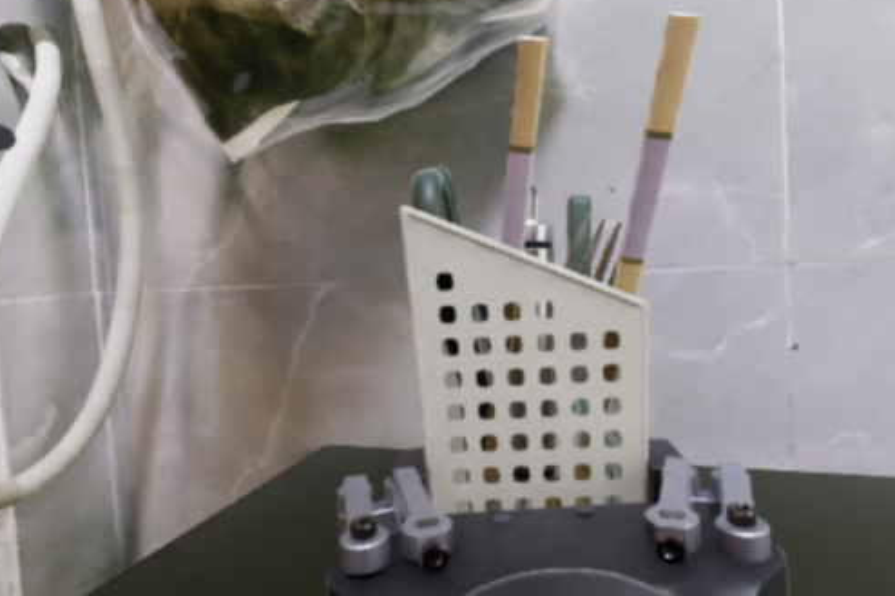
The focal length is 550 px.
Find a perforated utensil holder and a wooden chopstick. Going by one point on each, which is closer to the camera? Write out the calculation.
Perforated utensil holder: pixel (433, 241), depth ~ 16.9 cm
Wooden chopstick: pixel (526, 46), depth ~ 14.2 cm
Compare the depths: 14.2 < 16.9
Closer: wooden chopstick
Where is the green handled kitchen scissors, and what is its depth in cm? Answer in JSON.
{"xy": [435, 198], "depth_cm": 17.3}
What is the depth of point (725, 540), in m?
0.108
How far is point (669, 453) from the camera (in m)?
0.174
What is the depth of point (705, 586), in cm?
9.9
